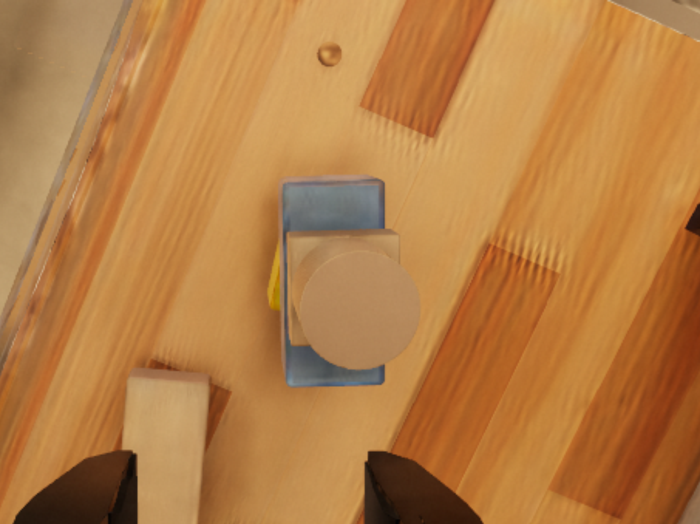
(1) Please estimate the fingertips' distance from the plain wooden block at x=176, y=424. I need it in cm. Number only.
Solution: 11.0
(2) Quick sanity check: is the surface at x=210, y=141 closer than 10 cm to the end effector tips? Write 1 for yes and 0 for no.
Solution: 0
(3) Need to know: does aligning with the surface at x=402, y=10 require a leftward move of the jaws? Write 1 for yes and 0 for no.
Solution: 0
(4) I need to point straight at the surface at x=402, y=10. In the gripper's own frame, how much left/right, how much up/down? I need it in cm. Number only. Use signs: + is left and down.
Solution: -5.3, -12.1
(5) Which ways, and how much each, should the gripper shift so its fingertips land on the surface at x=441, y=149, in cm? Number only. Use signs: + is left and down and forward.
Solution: -6.8, -7.4, 12.2
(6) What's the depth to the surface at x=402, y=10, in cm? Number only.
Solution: 30.4
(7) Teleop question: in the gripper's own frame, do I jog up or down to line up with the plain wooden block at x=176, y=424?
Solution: down
